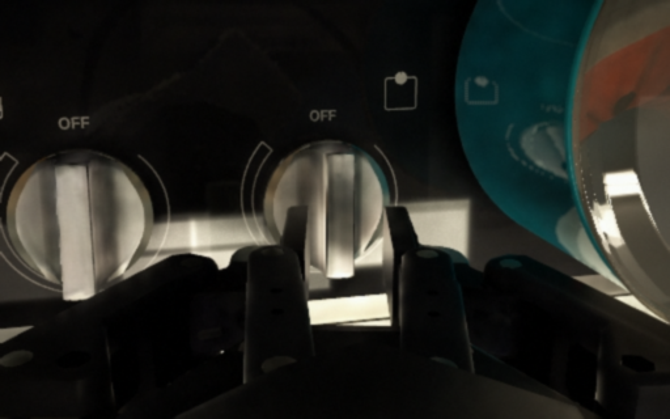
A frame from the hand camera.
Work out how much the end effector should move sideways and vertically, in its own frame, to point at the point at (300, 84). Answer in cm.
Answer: 1.4 centimeters to the left, 4.3 centimeters up.
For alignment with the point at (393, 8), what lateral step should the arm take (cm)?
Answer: 1.5 centimeters to the right.
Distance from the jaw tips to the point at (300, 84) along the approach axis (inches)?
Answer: About 0.8 inches.
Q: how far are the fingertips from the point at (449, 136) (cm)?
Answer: About 5.2 centimeters.
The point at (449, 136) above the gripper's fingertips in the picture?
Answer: Yes.
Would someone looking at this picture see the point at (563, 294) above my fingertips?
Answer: No.
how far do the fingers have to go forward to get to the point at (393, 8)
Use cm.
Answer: About 3.0 centimeters.
